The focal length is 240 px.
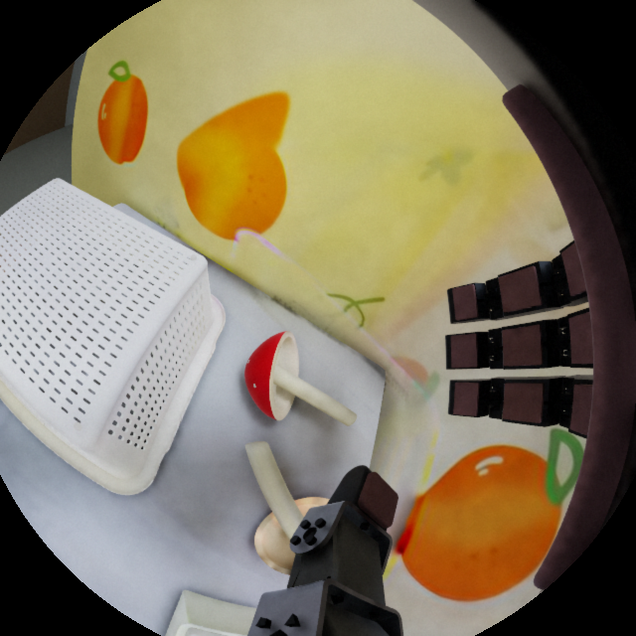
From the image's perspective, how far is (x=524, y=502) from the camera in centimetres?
10.1

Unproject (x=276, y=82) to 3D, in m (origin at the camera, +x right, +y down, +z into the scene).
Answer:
(-0.038, -0.219, 0.150)

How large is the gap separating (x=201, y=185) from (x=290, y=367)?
256 mm

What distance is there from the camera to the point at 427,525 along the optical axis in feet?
0.530

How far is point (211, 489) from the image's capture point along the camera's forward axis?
0.614 ft

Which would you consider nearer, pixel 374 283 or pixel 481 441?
pixel 481 441

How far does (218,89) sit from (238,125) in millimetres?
60

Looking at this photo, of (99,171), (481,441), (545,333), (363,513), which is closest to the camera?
(363,513)

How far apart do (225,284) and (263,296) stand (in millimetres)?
62

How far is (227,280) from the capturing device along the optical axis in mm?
343

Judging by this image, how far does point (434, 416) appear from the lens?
11.15 inches

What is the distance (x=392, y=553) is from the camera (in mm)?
160

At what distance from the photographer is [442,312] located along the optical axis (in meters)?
0.276

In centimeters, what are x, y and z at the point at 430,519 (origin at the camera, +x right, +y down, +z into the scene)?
(11.2, 20.0, 16.6)

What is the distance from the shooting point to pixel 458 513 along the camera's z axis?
5.79 inches

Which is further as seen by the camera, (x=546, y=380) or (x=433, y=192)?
(x=433, y=192)

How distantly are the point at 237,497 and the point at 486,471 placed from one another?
25.2cm
